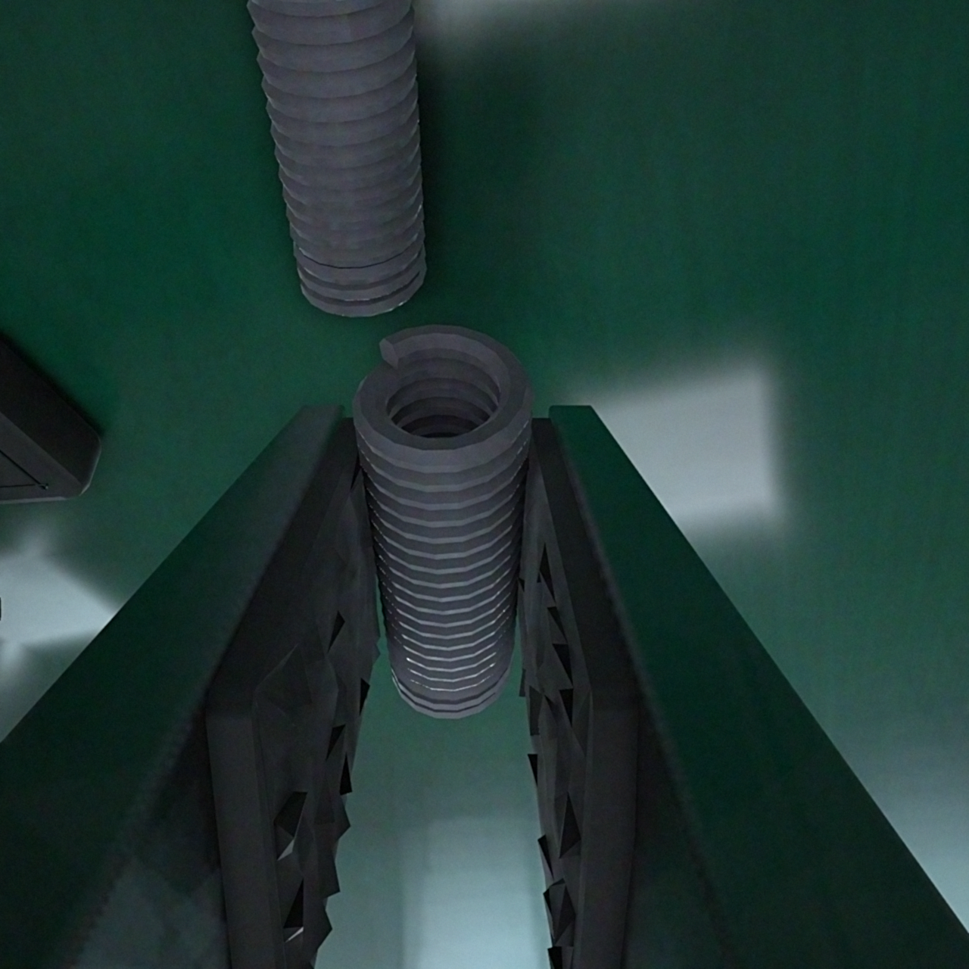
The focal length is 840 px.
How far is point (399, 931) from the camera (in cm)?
38.8
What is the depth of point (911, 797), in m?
0.26
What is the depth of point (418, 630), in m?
0.08
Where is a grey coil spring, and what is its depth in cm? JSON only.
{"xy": [442, 489], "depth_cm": 6.1}
